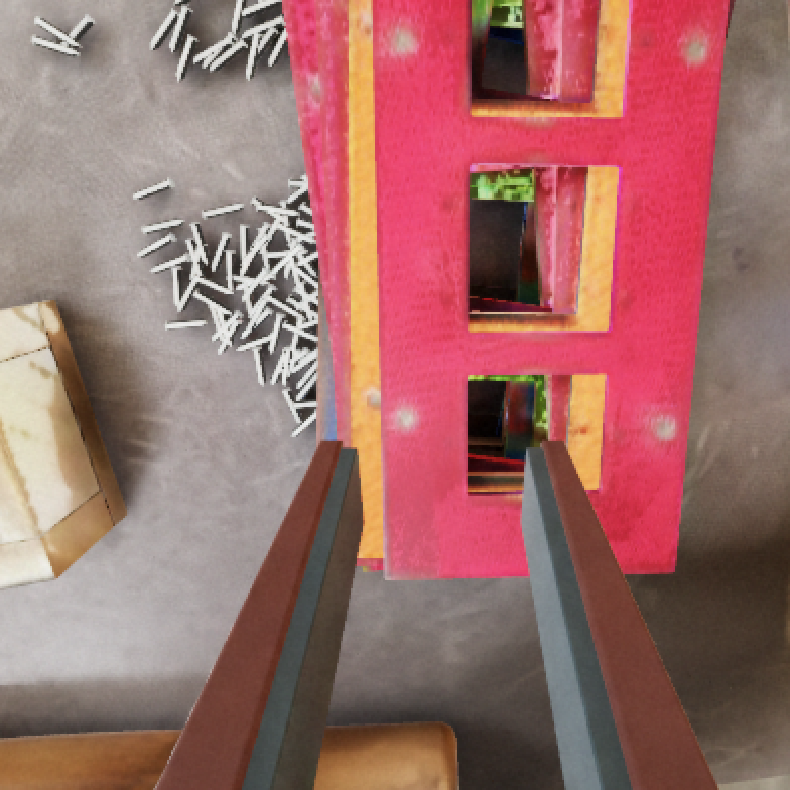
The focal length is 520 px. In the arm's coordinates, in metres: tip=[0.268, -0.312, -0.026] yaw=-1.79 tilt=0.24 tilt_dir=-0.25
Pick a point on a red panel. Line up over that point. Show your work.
Red panel: at (329, 7)
Going straight down, the gripper lands at: (442, 422)
Offset right in the picture ≈ -0.026 m
Offset up in the picture ≈ 0.101 m
Picture right, in the arm's axes = (cos(yaw), sin(yaw)) = (cos(-1.79), sin(-1.79)) = (-0.217, -0.976)
Picture up, in the arm's axes = (-sin(yaw), cos(yaw)) = (0.976, -0.217)
Move = offset right × picture right + offset up × picture up = -0.026 × (-0.217, -0.976) + 0.101 × (0.976, -0.217) = (0.104, 0.003) m
New position = tip + move = (0.268, -0.312) + (0.104, 0.003) = (0.372, -0.309) m
Length of the move = √(0.104² + 0.003²) = 0.104 m
Lined up before moving (within 0.02 m)? 0.104 ≥ 0.02, so no
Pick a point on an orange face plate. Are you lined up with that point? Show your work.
Orange face plate: at (359, 297)
Going straight down, the gripper lands at: (442, 422)
Offset right in the picture ≈ -0.021 m
Offset up in the picture ≈ 0.033 m
Picture right, in the arm's axes = (cos(yaw), sin(yaw)) = (cos(-1.79), sin(-1.79)) = (-0.217, -0.976)
Picture up, in the arm's axes = (-sin(yaw), cos(yaw)) = (0.976, -0.217)
Move = offset right × picture right + offset up × picture up = -0.021 × (-0.217, -0.976) + 0.033 × (0.976, -0.217) = (0.037, 0.013) m
New position = tip + move = (0.268, -0.312) + (0.037, 0.013) = (0.305, -0.299) m
Length of the move = √(0.037² + 0.013²) = 0.039 m
Lined up (within 0.02 m)? 0.039 ≥ 0.02, so no
